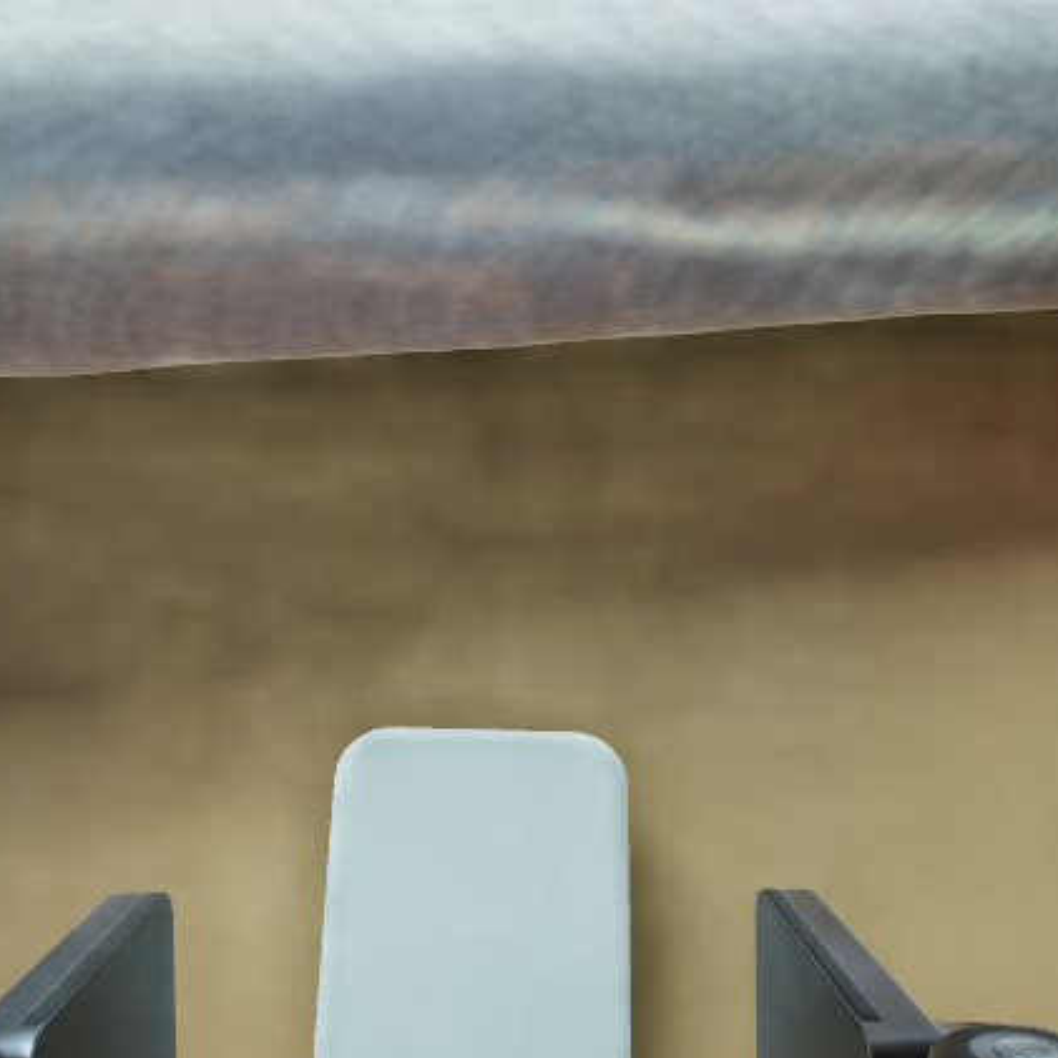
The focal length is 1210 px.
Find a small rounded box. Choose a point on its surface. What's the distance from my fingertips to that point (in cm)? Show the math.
Where the fingertips would meet: pixel (465, 974), depth ≈ 12.6 cm
Small rounded box: pixel (529, 850), depth ≈ 17.2 cm
Ahead = object depth - fingertip depth = 17.2 - 12.6 = 4.6 cm
Right of the fingertips ≈ 0.8 cm
Down from the fingertips ≈ -0.4 cm
Total distance = √(ahead² + right² + down²) = √(4.6² + 0.8² + (-0.4)²) = 4.7 cm
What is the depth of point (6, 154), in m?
0.158
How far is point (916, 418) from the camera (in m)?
0.218
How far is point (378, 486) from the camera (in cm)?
21.4
